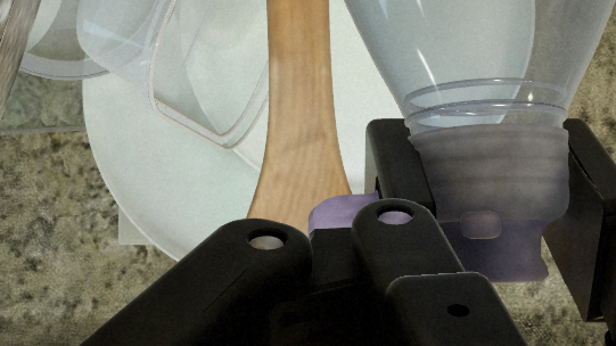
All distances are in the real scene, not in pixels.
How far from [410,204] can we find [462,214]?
0.021 meters

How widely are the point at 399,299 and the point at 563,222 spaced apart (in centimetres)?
6.6

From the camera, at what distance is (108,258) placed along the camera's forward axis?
0.730 metres

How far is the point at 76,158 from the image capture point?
746 mm

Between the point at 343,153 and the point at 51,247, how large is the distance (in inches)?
12.10

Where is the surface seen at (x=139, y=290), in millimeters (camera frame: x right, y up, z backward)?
(-133, -93, -722)

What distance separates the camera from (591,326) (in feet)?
2.140

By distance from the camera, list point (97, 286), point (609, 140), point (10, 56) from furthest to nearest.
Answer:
point (97, 286)
point (609, 140)
point (10, 56)

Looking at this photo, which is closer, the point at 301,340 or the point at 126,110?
the point at 301,340

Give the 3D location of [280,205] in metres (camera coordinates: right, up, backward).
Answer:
(-0.009, -0.011, -0.302)

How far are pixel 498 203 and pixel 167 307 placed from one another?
0.062 meters

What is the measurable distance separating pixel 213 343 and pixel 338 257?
0.094 feet

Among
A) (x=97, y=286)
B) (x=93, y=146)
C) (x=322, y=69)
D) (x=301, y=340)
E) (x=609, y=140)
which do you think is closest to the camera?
(x=301, y=340)

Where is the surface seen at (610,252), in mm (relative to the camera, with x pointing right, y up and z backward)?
(46, -12, -139)

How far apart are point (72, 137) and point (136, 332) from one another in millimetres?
671

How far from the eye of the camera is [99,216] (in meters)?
0.736

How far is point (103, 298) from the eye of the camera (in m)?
0.727

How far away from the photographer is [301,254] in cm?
12.0

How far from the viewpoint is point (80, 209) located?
740mm

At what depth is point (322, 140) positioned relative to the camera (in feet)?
0.986

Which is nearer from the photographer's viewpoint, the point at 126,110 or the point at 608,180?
the point at 608,180

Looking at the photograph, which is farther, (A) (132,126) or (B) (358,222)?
(A) (132,126)

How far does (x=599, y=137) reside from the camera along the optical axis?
66.7 cm
